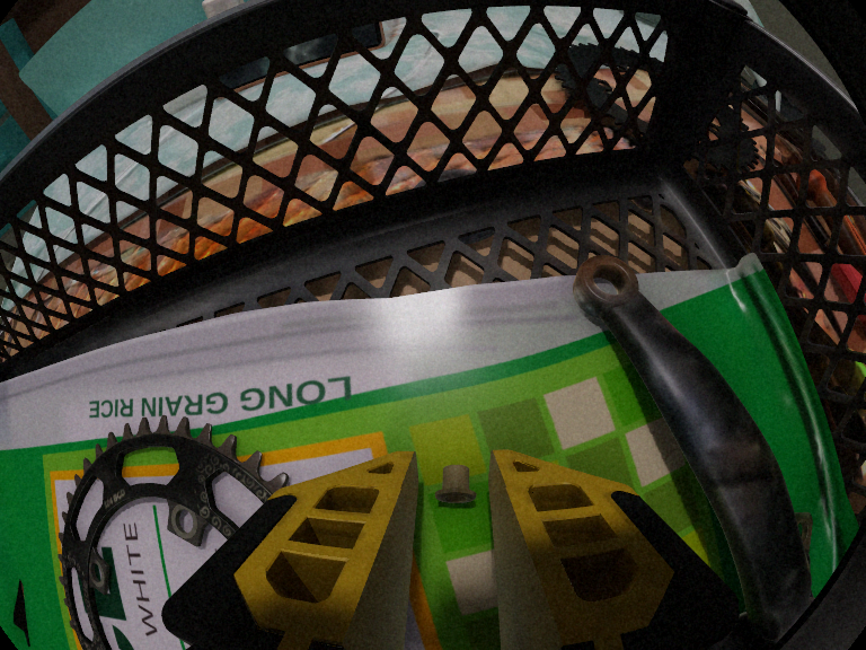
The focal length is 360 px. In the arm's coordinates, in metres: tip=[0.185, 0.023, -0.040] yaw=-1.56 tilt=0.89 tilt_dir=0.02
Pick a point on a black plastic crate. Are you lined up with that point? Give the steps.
Black plastic crate: pixel (332, 244)
Where the gripper would land if lowered vertically: (453, 466)
Gap right in the image ≈ -0.050 m
Gap up in the image ≈ 0.088 m
Image right, in the arm's axes = (cos(yaw), sin(yaw)) = (cos(-1.56), sin(-1.56)) = (0.011, -1.000)
Image up, in the arm's axes = (-sin(yaw), cos(yaw)) = (1.000, 0.011)
Move = gap right × image right + gap up × image up = -0.050 × (0.011, -1.000) + 0.088 × (1.000, 0.011) = (0.087, 0.051) m
New position = tip + move = (0.185, 0.023) + (0.087, 0.051) = (0.272, 0.074) m
Length of the move = √(0.087² + 0.051²) = 0.101 m
Lined up (within 0.02 m)? 0.101 ≥ 0.02, so no
